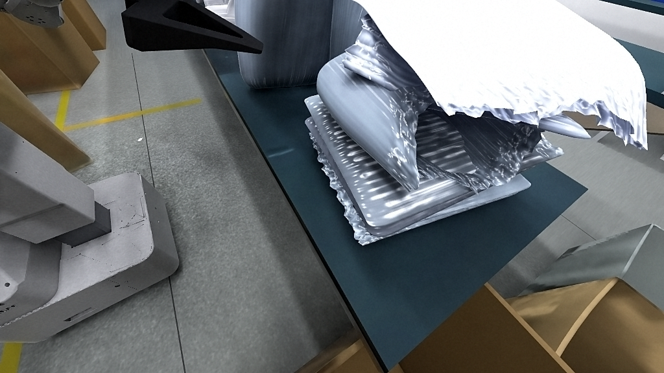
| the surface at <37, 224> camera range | 64.9 centimeters |
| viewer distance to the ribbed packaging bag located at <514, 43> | 16.7 centimeters |
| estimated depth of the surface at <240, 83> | 48.9 centimeters |
